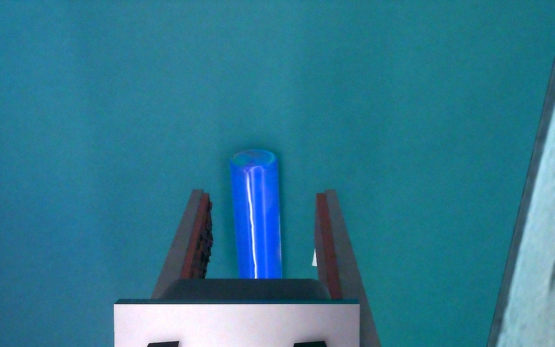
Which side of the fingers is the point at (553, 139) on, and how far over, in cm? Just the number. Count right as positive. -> 11.2
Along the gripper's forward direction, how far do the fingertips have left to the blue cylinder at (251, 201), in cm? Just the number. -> 1.7
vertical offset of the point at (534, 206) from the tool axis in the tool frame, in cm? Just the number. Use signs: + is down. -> 1.7
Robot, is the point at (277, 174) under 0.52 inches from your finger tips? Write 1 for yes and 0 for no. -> 0
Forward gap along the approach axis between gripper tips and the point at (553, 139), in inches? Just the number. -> 1.4
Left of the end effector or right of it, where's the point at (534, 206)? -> right
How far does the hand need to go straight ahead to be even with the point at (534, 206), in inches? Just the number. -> 1.4
